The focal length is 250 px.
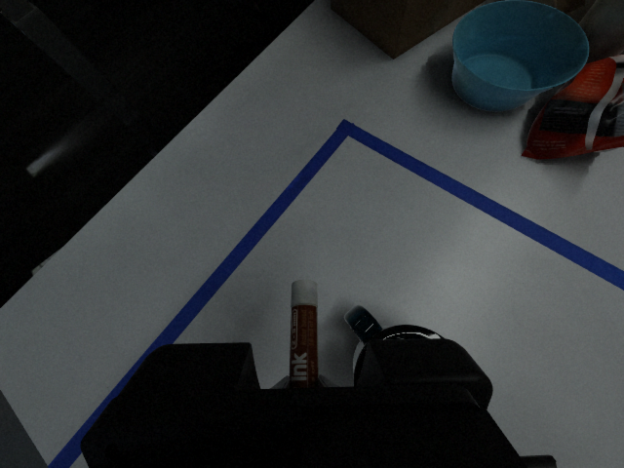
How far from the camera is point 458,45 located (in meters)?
0.393

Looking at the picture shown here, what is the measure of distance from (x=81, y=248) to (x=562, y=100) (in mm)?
753

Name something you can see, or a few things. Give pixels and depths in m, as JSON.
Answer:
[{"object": "orange marker", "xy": [306, 331], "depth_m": 0.145}, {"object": "blue bowl", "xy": [498, 36], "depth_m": 0.408}]

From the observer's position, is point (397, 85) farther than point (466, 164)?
Yes

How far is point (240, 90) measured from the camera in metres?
0.469

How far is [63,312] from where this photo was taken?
14.44 inches

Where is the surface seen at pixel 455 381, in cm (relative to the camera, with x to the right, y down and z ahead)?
(2.5, 2.6, 4.3)

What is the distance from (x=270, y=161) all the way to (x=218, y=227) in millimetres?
138

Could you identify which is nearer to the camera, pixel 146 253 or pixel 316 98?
pixel 146 253

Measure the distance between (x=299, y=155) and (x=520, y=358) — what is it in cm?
40.3

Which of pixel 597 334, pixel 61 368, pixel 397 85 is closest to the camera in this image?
pixel 597 334

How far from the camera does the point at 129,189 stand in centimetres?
42.4

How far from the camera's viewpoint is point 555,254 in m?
0.323

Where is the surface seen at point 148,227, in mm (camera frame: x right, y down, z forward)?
(-263, -10, 397)

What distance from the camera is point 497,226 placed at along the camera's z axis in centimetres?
34.1

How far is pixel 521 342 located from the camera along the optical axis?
296 mm

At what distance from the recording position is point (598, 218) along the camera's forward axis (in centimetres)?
33.1

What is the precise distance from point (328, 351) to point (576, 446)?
277 millimetres
